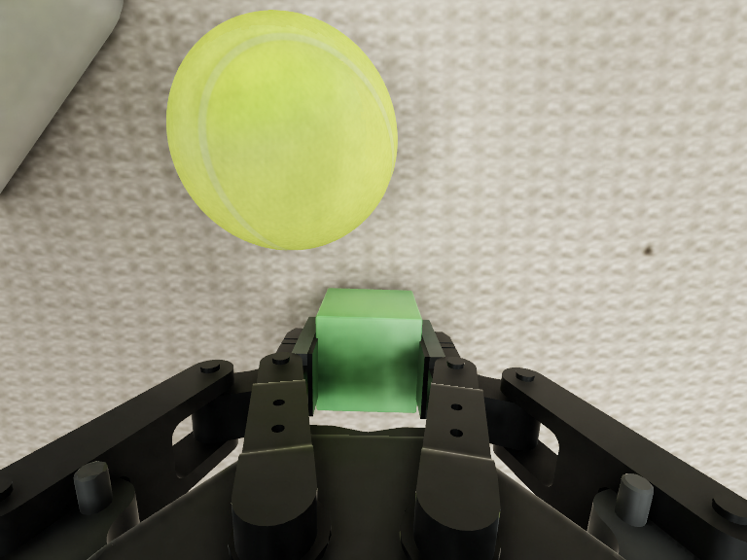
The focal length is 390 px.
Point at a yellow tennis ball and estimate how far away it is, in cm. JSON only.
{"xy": [240, 106], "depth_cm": 8.7}
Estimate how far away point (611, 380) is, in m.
0.179
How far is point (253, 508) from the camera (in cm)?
5.3
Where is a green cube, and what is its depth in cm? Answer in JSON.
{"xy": [379, 350], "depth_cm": 13.2}
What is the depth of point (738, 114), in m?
0.149
